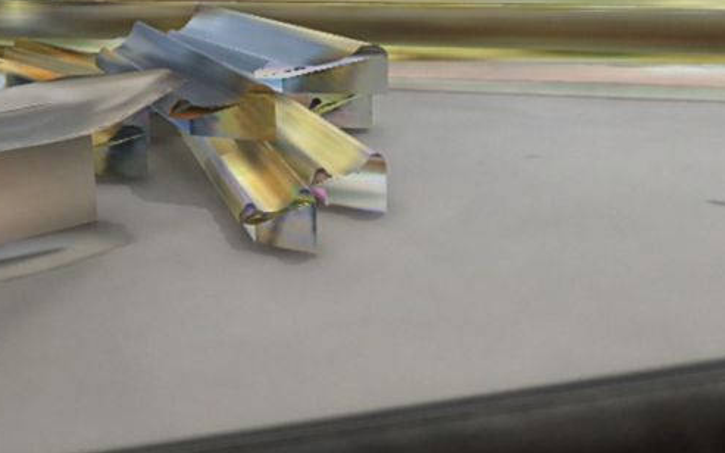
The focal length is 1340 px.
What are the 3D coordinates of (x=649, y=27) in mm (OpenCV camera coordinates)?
(89, -63, 428)

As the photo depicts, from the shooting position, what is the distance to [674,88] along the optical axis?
442 millimetres

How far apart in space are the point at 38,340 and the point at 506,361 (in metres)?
0.083

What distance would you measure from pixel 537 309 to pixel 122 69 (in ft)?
0.553

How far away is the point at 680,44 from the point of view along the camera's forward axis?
0.428 meters

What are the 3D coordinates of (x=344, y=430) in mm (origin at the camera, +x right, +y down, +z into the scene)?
(-3, 31, 206)

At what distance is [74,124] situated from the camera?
0.282m

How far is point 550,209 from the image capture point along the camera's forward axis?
1.034 ft

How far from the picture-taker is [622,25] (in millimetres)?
430

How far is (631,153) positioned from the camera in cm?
36.3

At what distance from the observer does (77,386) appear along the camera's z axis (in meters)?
0.221

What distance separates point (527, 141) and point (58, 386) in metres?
0.191

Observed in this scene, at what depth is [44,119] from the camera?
0.285 m

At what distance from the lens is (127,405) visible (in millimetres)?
214

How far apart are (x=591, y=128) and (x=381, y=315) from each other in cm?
15.9

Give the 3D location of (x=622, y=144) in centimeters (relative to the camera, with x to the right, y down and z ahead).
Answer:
(7.0, -2.2, 37.2)
